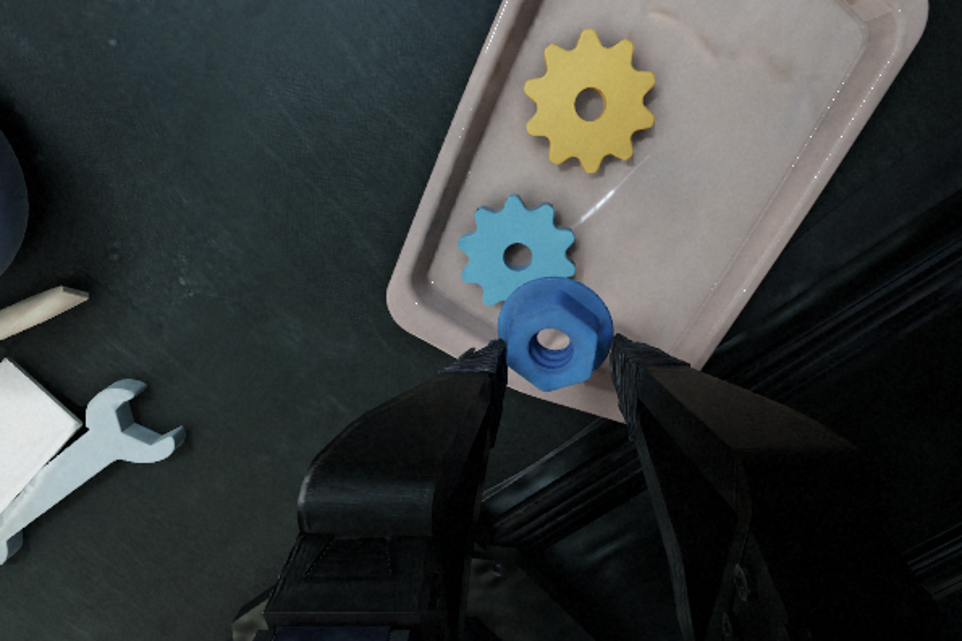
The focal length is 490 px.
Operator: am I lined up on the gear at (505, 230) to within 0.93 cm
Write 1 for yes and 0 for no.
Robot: 0
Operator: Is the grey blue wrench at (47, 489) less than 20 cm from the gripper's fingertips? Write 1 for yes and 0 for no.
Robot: 0
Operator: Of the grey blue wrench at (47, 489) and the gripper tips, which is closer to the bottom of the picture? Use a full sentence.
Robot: The grey blue wrench at (47, 489) is closer to the bottom edge than the gripper tips.
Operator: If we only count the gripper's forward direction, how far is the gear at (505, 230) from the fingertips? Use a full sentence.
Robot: The approach depth from the fingertips to the gear at (505, 230) is about 7.6 cm.
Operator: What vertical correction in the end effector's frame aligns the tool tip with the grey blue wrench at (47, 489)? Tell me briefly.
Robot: Move 12.8 cm down.
